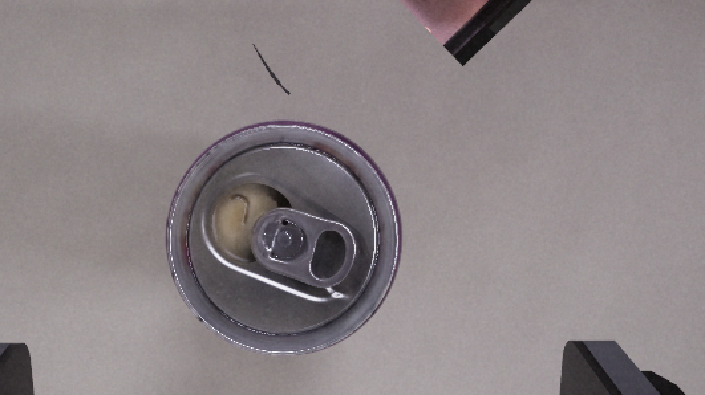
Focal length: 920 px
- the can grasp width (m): 0.054
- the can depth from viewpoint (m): 0.214
